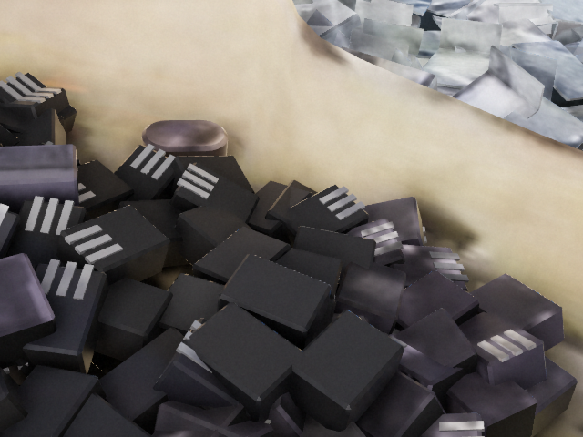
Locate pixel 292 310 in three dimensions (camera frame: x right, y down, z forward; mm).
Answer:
(0, 16, 125)

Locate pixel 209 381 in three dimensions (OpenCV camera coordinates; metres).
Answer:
(-0.013, 0.026, 0.114)

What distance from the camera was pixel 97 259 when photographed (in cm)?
13.0

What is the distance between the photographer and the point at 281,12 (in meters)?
0.184

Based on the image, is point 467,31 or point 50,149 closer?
point 50,149

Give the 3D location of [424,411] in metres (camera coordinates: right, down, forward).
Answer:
(0.022, 0.032, 0.118)

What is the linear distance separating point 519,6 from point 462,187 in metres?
0.111

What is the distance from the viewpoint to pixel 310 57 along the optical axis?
181mm

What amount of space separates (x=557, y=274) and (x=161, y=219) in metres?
0.093

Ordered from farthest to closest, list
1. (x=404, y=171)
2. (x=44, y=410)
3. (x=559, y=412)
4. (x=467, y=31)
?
1. (x=467, y=31)
2. (x=404, y=171)
3. (x=559, y=412)
4. (x=44, y=410)

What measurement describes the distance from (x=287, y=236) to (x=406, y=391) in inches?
1.97

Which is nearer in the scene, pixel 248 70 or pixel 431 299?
pixel 431 299

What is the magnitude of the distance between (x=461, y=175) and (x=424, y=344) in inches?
2.35

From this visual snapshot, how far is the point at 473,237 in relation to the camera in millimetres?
176

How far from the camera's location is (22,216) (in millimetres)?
140

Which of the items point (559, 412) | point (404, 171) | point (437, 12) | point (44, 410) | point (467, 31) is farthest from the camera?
point (437, 12)

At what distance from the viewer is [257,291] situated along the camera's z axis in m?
0.127

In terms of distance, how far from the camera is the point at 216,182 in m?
0.162

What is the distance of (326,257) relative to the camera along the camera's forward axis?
0.484 feet

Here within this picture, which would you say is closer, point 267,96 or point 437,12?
point 267,96

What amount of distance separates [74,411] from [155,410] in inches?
0.49

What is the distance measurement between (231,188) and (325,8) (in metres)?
0.106

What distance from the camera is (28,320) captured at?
11.6 centimetres
